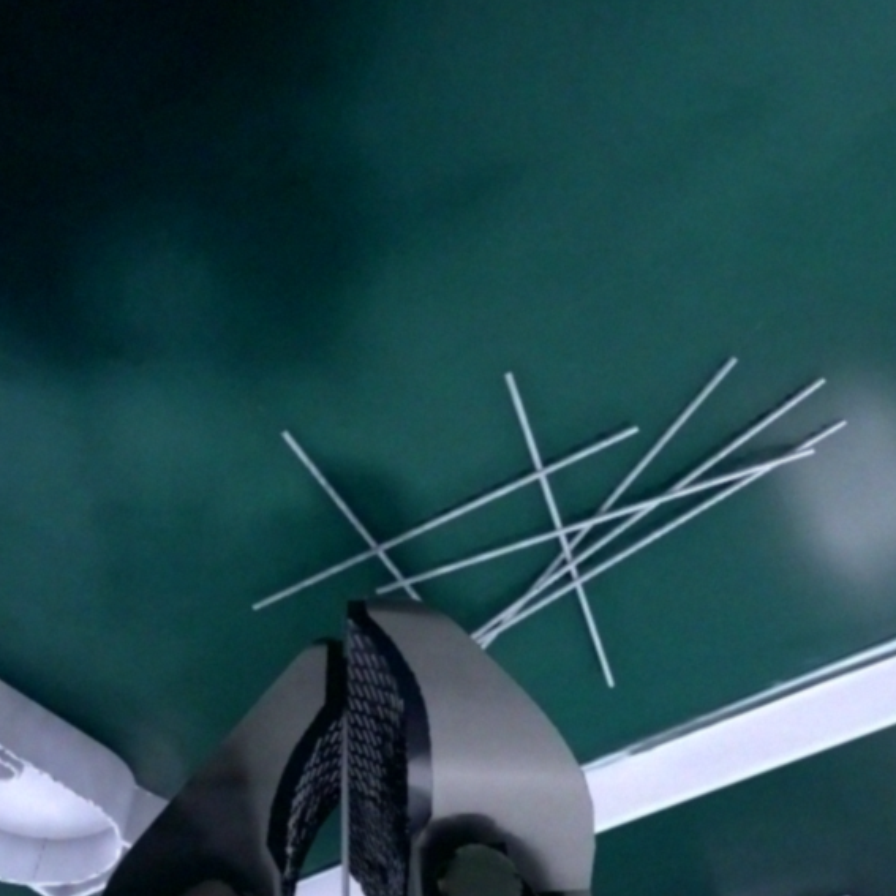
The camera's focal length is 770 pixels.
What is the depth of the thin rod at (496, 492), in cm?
19.0
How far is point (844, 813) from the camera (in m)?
0.279
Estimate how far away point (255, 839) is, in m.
0.091
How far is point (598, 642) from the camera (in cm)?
20.7
